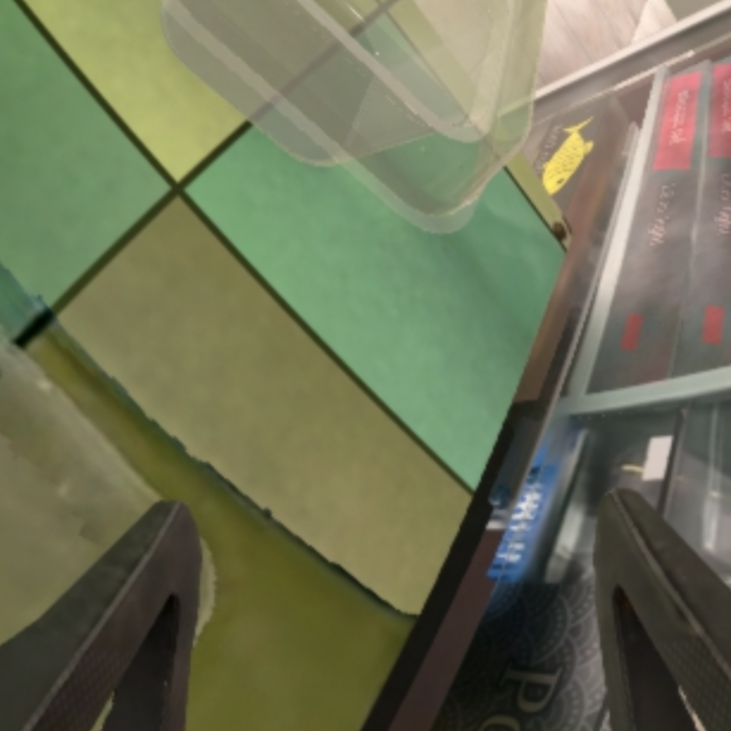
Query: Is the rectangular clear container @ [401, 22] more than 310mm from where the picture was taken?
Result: no
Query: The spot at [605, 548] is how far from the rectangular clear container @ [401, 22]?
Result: 140mm
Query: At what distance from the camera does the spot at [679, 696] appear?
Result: 84mm
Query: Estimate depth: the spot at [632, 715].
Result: 84mm
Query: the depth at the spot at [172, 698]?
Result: 90mm
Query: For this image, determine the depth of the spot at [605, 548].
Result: 97mm
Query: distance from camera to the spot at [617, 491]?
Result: 96mm
